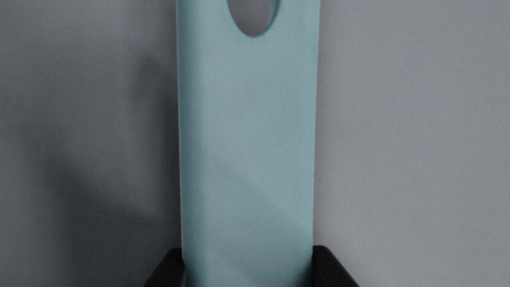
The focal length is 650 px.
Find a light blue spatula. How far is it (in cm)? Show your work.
Location: (233, 195)
Edge pixels: (180, 174), (313, 174)
Span in the image = 313 − 180 = 133 px
Real span ≈ 2.1 cm
Depth = focal length × real span ÷ span in the image = 650 × 2.1 ÷ 133 = 10.3 cm
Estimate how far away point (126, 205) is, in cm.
12.5
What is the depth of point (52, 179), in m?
0.124
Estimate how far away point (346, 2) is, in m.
0.132
